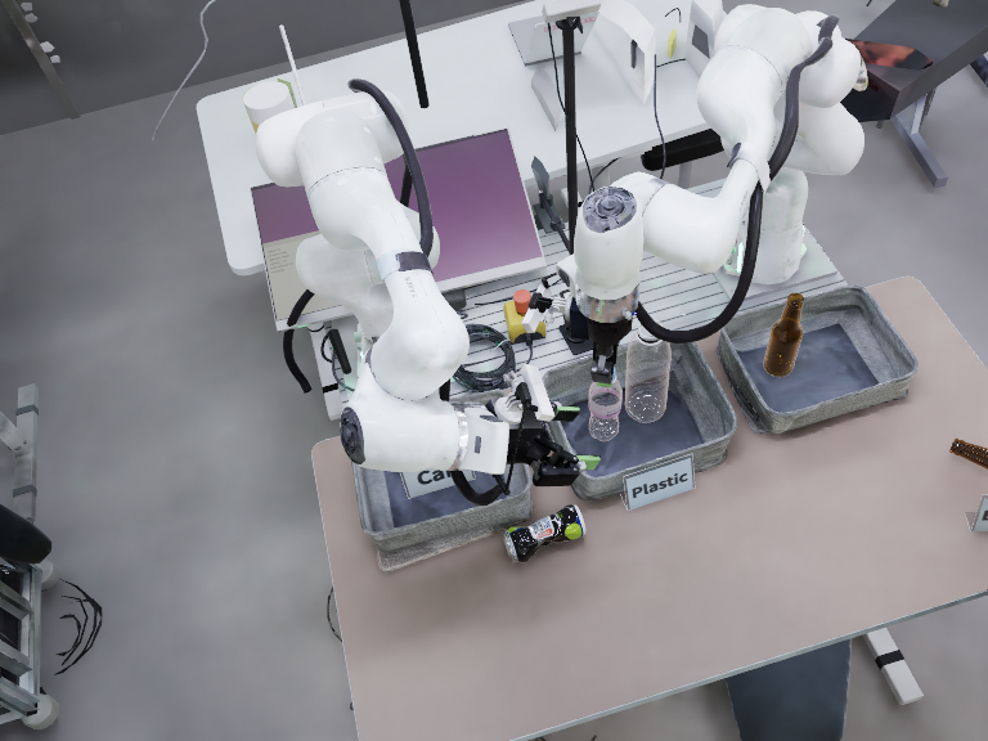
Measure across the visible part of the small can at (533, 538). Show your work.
Real size ≈ 13.3 cm
Endpoints: (506, 549), (582, 519)
Size in the image = √((582 - 506)² + (549 - 519)²) = 82 px
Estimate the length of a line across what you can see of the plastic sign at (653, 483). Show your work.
Real size ≈ 13.1 cm
Endpoints: (620, 495), (694, 470)
Size in the image = √((694 - 620)² + (495 - 470)²) = 78 px
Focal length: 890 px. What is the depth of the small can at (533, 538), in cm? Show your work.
Distance = focal length × real size / size in the image = 890 × 13.3 / 82 = 144.4 cm
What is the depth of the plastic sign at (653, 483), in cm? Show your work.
Distance = focal length × real size / size in the image = 890 × 13.1 / 78 = 149.5 cm
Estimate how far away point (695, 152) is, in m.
2.471
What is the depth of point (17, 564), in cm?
233.3
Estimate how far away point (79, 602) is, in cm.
244.0
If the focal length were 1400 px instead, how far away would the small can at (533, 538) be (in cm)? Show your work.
Distance = focal length × real size / size in the image = 1400 × 13.3 / 82 = 227.1 cm
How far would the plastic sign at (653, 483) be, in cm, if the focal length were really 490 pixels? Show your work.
Distance = focal length × real size / size in the image = 490 × 13.1 / 78 = 82.3 cm
